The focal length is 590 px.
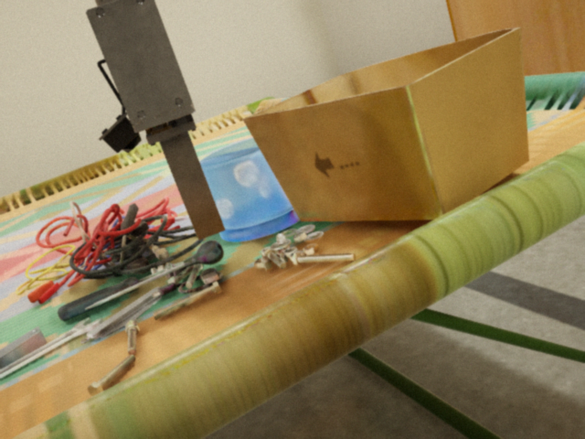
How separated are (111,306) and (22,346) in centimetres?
7.7

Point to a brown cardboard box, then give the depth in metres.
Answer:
[377, 160], 0.429 metres

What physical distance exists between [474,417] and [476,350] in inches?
6.80

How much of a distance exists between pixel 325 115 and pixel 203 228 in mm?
137

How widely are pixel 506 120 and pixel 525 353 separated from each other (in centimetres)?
65.0

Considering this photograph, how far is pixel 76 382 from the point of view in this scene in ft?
1.298

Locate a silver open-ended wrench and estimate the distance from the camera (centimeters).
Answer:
(85,323), 48.4 centimeters

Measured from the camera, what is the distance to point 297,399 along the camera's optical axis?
1.070m

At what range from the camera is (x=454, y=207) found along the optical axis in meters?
0.418

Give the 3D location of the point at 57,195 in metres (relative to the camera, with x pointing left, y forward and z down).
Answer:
(0.509, 1.270, -0.052)

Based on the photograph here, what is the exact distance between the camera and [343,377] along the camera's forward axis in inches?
42.85

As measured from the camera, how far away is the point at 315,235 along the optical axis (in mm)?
515

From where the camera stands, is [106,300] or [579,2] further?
[579,2]

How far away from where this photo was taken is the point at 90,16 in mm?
374

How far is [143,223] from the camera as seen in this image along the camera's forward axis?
0.587 m

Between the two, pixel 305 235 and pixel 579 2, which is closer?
pixel 305 235

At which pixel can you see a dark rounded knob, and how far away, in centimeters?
(211,254), 50.2 centimeters

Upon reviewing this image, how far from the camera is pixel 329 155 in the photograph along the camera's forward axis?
0.465 m

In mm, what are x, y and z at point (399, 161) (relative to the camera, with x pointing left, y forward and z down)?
(-76, 414, -41)

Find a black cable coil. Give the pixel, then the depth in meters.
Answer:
(132, 264), 0.562 meters
